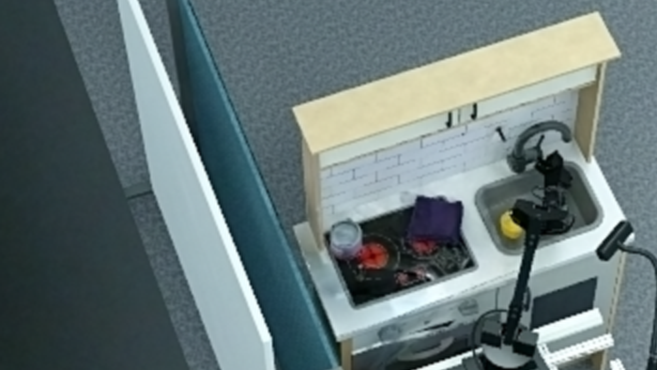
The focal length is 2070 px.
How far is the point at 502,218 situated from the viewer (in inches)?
168.50

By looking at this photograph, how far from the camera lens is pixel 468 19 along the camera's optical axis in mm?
5322

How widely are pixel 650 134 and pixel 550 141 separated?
2.730ft

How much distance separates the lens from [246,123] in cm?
517.0

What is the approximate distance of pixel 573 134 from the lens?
14.318 feet

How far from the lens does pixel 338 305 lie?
417.0 centimetres

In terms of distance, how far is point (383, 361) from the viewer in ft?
14.089

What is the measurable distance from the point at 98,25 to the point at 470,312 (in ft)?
5.188

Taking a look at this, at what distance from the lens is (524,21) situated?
17.434 feet

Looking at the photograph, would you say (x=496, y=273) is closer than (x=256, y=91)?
Yes

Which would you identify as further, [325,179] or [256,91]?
[256,91]

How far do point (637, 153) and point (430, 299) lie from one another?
3.669 ft

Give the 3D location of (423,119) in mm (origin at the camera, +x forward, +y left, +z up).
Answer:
(3899, -179, 124)

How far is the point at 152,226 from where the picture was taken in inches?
197.53

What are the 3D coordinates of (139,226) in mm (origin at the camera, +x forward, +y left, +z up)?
(5018, 457, -100)

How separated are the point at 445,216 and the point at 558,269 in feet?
0.839

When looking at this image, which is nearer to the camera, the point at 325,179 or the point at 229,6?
the point at 325,179

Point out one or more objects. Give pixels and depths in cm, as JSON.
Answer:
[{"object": "can", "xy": [350, 248], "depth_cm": 418.3}, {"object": "purple cloth", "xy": [430, 218], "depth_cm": 425.6}]
